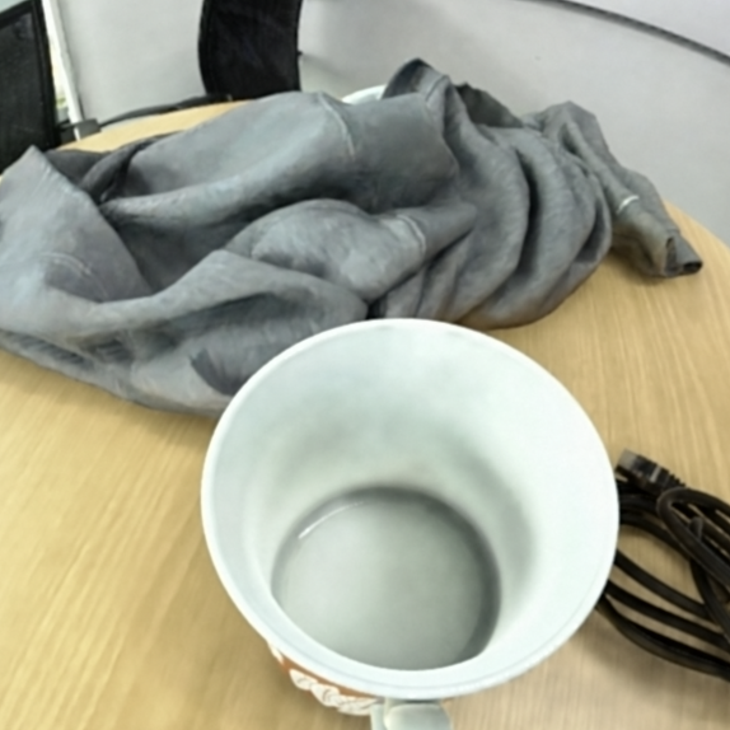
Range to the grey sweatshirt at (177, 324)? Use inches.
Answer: 7.2
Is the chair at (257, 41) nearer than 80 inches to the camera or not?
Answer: Yes
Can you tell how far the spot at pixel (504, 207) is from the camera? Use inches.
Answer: 10.1
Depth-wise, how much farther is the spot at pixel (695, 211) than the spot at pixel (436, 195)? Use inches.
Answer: 40.0
